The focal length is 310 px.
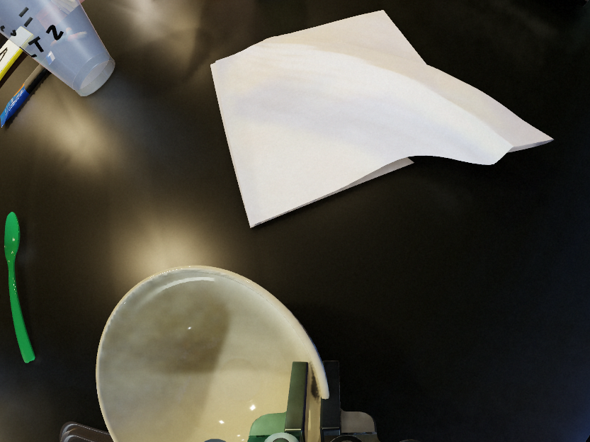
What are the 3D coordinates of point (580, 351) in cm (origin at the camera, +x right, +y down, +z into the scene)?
(18.5, 8.6, 12.7)

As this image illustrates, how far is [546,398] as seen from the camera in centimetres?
12.4

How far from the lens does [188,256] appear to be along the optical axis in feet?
0.64

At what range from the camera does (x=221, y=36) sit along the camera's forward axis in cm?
26.7

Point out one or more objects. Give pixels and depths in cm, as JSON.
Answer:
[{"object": "black napkin holder", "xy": [569, 0], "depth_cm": 20.1}, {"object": "tall translucent cup", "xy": [59, 40], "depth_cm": 20.2}, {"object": "white napkin", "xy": [309, 100], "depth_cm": 20.8}, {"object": "green spoon", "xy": [13, 242], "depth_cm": 23.6}]

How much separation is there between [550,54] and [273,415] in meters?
0.37

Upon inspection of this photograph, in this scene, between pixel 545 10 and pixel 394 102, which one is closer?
pixel 394 102

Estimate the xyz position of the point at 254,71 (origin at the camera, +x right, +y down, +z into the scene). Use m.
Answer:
(-0.035, -0.123, 0.235)

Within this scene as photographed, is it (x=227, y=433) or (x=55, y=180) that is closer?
(x=227, y=433)

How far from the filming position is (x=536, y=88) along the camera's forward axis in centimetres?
19.3

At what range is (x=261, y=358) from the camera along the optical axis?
158mm

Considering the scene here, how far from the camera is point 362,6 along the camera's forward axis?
0.828 feet

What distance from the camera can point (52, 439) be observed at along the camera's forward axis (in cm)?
16.6

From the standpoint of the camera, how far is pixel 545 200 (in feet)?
0.54

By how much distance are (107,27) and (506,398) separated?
1.977 feet

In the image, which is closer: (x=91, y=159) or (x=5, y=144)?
(x=91, y=159)

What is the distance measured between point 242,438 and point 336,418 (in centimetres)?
8.3

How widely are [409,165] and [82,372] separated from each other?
0.936 ft
